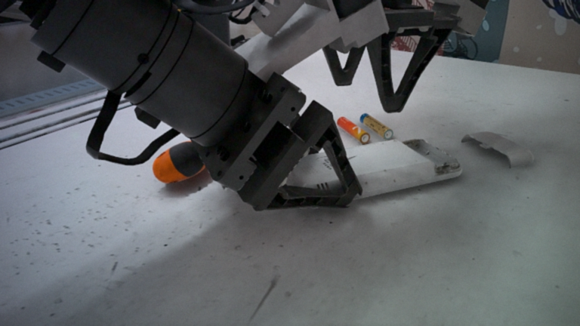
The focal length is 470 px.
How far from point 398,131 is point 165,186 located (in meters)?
0.22

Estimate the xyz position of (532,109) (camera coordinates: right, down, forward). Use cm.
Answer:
(25.3, -5.6, 49.7)

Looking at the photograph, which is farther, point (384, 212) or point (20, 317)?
point (384, 212)

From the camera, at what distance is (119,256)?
26.5 centimetres

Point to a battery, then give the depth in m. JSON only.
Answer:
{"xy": [359, 132], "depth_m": 0.410}

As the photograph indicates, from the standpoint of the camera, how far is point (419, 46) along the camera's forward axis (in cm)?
36.0

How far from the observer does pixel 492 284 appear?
0.25 metres

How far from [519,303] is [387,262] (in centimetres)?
6.7

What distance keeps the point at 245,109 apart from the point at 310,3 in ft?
0.27

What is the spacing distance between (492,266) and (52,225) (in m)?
0.26

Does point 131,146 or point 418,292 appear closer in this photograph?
point 418,292

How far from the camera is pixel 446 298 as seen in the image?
9.30 inches

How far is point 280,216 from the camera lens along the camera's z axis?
0.998 ft

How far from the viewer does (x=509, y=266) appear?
260 mm

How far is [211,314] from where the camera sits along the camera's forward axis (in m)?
0.23

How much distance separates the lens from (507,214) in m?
0.31

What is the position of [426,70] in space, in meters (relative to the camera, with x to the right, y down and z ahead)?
(0.183, -0.124, 0.639)

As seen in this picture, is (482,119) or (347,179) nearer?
(347,179)
